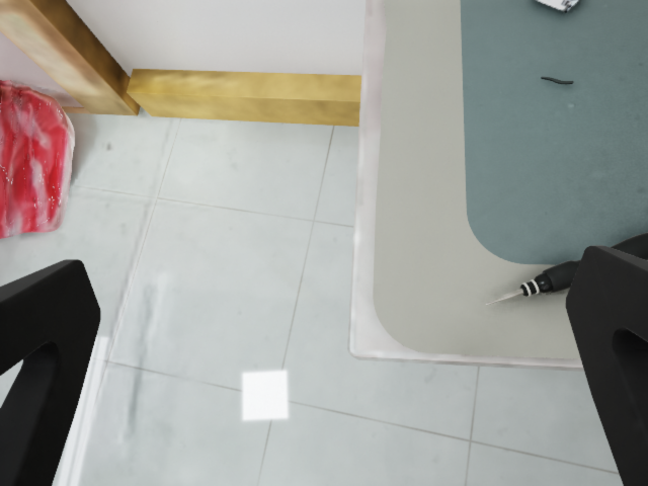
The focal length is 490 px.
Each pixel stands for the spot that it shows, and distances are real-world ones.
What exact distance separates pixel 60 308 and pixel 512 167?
0.867ft

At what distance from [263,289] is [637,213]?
738mm

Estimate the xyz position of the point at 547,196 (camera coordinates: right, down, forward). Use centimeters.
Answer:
(12.8, -2.6, 27.9)

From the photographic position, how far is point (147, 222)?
39.93 inches

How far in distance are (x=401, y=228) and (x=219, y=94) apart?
30.71 inches

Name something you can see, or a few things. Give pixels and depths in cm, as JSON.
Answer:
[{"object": "black precision screwdriver", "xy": [546, 279], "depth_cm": 25.3}]

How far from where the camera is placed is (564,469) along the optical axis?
2.576ft

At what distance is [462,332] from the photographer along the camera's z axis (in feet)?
0.867

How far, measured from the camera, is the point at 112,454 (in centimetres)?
89.1

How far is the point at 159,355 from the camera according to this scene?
93.1cm

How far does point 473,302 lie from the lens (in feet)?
0.879

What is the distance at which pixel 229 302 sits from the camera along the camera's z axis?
94.1 centimetres

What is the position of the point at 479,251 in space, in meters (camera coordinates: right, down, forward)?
(0.088, 0.005, 0.275)

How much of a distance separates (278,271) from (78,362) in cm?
86.2

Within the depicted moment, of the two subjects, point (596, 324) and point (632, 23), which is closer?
point (596, 324)

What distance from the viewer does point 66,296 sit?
0.265 feet

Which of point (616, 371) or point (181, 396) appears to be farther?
point (181, 396)

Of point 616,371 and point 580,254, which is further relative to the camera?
point 580,254
